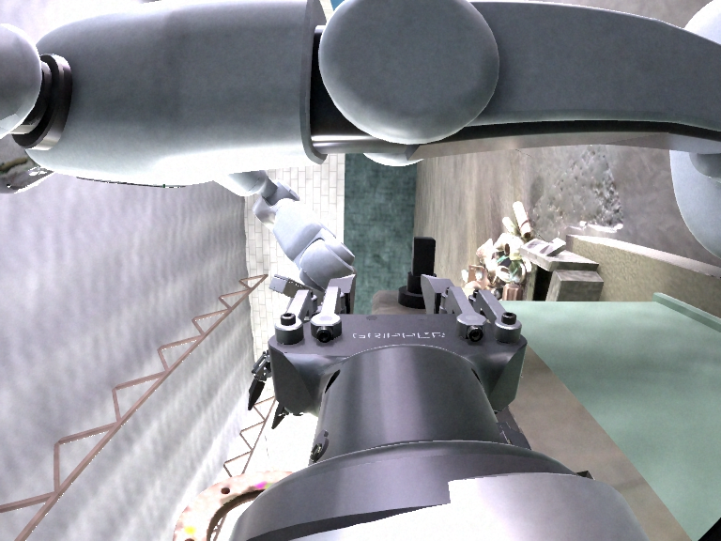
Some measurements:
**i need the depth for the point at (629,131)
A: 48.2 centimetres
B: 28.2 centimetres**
B

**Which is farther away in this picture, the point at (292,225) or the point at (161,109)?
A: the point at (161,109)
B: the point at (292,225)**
B

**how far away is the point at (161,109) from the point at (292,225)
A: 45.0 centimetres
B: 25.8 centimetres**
A

